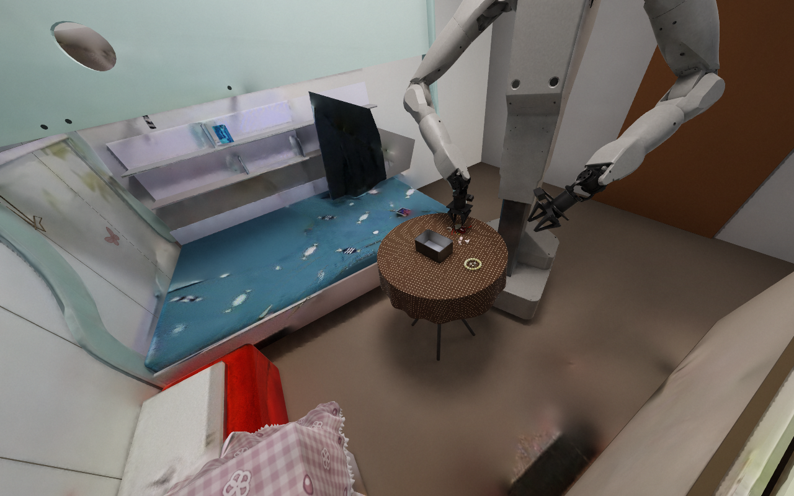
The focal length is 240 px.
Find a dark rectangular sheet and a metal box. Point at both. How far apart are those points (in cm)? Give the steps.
Dark rectangular sheet: at (338, 140), depth ≈ 182.7 cm
Metal box: at (435, 246), depth ≈ 111.8 cm
Gap across the image ≈ 103.3 cm
Depth gap = 182.7 - 111.8 = 70.9 cm
Distance = √(gap across the image² + depth gap²) = √(103.3² + 70.9²) = 125.3 cm
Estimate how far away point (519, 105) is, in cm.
91.1
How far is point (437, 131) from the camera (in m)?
1.010
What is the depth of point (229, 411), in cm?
103.4
